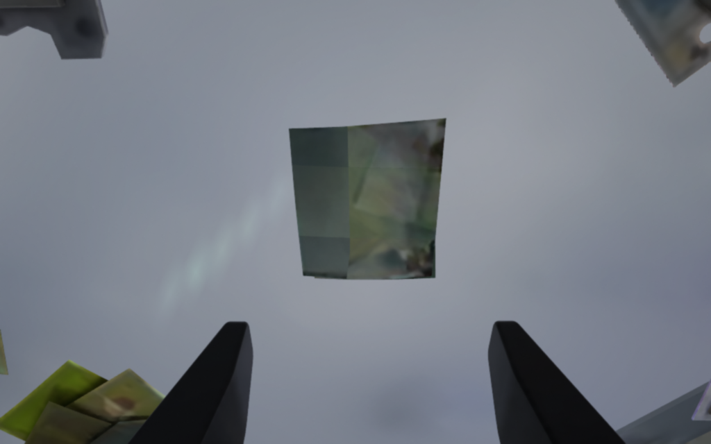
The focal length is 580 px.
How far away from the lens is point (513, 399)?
0.098m

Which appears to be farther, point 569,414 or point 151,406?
point 151,406

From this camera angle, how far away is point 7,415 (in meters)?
0.189

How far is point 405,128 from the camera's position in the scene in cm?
13.7

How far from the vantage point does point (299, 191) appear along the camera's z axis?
14.6 cm

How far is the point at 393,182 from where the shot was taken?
144 millimetres

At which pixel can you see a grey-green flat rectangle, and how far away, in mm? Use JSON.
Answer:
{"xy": [393, 193], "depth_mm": 146}

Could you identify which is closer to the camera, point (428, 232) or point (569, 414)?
point (569, 414)

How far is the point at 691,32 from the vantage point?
126mm

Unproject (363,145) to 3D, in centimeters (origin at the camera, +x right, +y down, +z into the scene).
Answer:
(0.2, -1.8, 13.9)

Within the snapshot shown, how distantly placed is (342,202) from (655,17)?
0.266 ft

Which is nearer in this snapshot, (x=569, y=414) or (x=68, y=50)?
(x=569, y=414)

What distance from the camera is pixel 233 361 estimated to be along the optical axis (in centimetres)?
9.9

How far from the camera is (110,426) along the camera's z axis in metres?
0.186

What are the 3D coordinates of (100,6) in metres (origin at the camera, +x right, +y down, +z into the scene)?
(-0.054, -0.045, 0.122)

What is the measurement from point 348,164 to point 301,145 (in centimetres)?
1.2

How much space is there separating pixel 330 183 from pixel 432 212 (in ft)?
0.089
